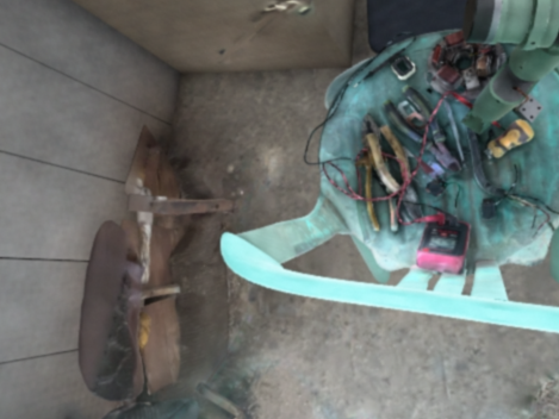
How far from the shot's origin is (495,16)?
496mm

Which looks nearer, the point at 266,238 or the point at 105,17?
the point at 266,238

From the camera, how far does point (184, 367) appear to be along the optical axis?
143.1cm

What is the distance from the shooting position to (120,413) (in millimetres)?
1240

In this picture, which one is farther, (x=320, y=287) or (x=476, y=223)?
(x=476, y=223)

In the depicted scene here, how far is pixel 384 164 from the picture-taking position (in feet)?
2.94

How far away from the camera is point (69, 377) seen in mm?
1246

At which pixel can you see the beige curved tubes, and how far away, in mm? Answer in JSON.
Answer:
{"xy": [373, 156], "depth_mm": 898}

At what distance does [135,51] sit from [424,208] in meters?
0.89

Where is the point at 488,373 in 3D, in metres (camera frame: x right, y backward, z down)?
(0.448, -1.233, 0.349)

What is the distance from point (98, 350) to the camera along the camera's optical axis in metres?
1.16

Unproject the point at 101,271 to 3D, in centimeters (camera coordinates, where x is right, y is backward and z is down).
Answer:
(-38.8, -118.8, 13.4)

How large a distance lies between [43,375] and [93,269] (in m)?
0.24

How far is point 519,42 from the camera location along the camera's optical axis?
520 millimetres

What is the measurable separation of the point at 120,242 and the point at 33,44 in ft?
1.55

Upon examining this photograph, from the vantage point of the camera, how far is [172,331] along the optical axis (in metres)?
1.40

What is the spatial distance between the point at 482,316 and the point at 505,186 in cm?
47.0

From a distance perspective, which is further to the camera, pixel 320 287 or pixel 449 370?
pixel 449 370
